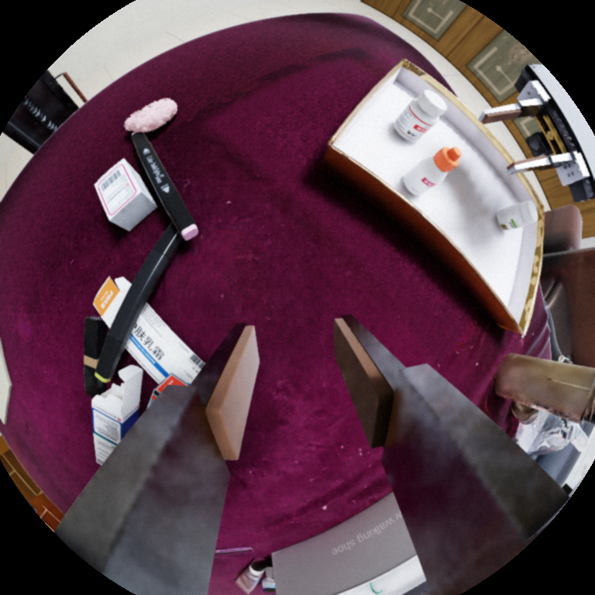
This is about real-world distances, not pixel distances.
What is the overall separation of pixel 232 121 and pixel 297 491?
1.253ft

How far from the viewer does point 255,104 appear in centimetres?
18.2

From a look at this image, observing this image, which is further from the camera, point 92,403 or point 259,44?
point 259,44

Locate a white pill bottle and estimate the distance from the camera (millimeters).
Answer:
(409, 122), 179 millimeters

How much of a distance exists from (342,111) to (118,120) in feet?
0.850

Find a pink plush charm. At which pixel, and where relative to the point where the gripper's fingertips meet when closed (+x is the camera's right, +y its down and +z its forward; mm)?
[159, 114], offset (-130, -189, 61)

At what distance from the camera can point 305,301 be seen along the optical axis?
0.619ft

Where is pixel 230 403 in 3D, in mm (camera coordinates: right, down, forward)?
(-14, 21, 43)

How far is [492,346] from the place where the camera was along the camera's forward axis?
0.741 feet

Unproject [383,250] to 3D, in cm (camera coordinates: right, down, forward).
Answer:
(7.9, -4.3, 20.0)

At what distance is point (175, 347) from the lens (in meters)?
0.160

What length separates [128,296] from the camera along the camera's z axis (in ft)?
0.453

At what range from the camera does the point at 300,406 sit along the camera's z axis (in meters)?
0.187

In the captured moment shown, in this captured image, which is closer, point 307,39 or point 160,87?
point 160,87

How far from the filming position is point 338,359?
0.076 metres

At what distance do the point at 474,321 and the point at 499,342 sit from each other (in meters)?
0.072

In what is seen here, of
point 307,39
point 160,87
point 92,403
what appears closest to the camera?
point 92,403

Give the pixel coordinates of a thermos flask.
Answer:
(522, 382)

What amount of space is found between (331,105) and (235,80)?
0.116m

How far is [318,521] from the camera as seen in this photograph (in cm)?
18.7
